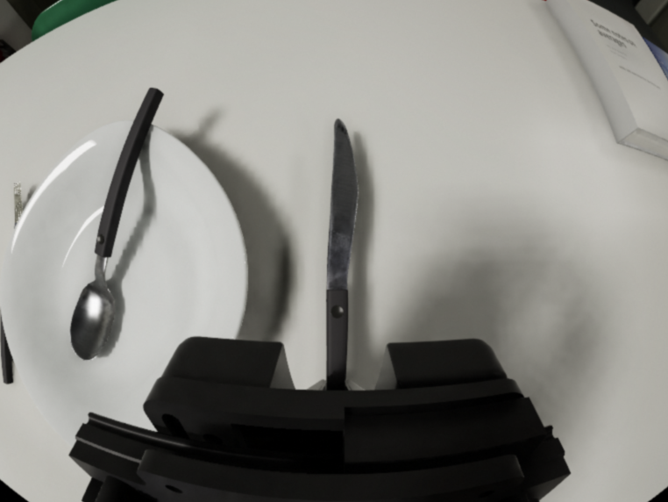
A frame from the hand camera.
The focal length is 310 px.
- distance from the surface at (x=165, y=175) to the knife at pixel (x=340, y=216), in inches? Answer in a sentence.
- As the crow flies, the surface at (x=165, y=175) to the knife at pixel (x=340, y=216) is 4.5 in.
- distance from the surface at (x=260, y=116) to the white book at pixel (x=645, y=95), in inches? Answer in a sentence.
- As the crow flies, the surface at (x=260, y=116) to the white book at pixel (x=645, y=95) is 16.3 in.
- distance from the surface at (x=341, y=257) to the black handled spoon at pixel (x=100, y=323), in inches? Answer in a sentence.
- As the crow flies, the surface at (x=341, y=257) to the black handled spoon at pixel (x=100, y=323) is 7.0 in.
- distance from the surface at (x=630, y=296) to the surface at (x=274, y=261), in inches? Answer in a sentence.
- As the crow flies, the surface at (x=630, y=296) to the surface at (x=274, y=261) is 11.8 in.
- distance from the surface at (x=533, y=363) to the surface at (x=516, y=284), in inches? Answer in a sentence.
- As the crow flies, the surface at (x=533, y=363) to the surface at (x=516, y=284) is 2.3 in.
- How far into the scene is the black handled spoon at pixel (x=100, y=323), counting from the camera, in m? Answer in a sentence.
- The black handled spoon at pixel (x=100, y=323) has a depth from the camera of 0.175 m.
